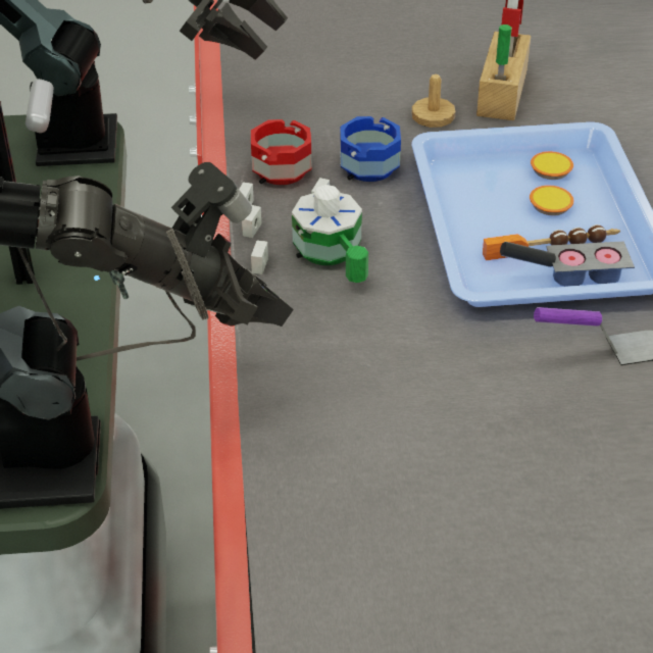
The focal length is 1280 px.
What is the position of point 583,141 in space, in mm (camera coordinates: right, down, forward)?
(336, -242, 1676)

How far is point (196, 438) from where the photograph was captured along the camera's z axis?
2.401 m

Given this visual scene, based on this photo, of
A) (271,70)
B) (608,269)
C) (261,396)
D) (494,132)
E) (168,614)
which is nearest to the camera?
(261,396)

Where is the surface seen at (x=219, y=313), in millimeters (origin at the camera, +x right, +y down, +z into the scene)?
(-103, -12, 1233)

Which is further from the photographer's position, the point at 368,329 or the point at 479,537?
the point at 368,329

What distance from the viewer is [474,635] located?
1127 mm

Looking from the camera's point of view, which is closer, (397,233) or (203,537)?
(397,233)

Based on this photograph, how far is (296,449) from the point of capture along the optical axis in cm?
129.2

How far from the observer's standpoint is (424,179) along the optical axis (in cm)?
158.5

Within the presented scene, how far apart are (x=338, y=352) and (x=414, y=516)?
0.793 ft

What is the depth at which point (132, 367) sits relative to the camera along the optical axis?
254.3 cm

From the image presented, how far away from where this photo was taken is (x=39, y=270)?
5.138 feet

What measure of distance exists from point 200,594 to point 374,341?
88.5cm

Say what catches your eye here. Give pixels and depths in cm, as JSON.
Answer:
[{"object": "blue octagonal container", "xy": [364, 137], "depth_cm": 167.0}, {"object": "green container", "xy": [329, 244], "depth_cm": 147.6}, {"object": "holder", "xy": [506, 95], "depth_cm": 171.6}, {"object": "pan", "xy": [603, 274], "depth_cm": 146.9}, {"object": "spatula", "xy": [623, 350], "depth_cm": 139.6}, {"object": "red octagonal container", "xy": [275, 152], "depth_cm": 166.1}]

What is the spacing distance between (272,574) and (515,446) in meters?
0.289

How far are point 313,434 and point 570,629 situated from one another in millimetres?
329

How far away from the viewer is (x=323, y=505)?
123.7 cm

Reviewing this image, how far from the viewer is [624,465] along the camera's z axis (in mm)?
1274
